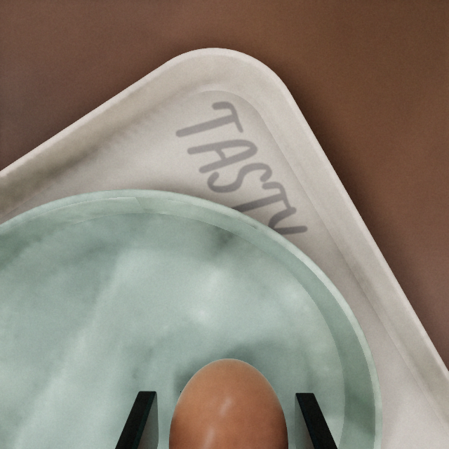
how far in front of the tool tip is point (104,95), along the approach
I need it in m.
0.02 metres.

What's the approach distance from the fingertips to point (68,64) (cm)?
2 centimetres.

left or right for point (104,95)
Left.

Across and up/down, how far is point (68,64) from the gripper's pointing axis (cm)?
6 centimetres left, 14 centimetres up.

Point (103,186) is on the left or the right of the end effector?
Left.

